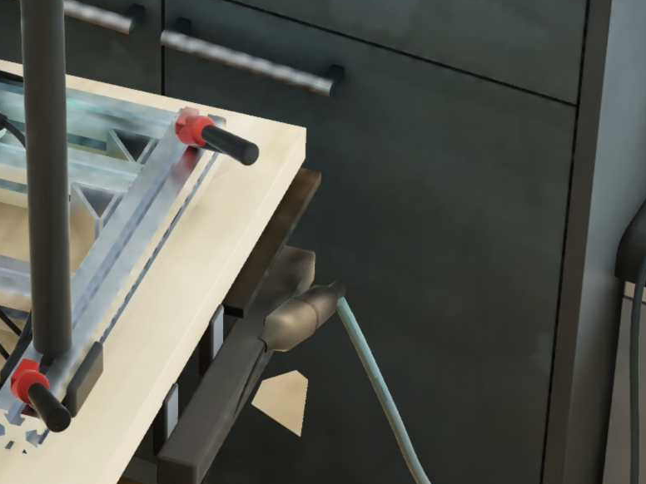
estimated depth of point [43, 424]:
2.3 metres
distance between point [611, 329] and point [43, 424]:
0.9 metres
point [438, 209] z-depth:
3.0 metres
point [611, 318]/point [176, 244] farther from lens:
point [611, 318]
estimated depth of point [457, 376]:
3.1 metres
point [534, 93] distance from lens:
2.8 metres
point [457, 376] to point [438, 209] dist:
0.2 metres
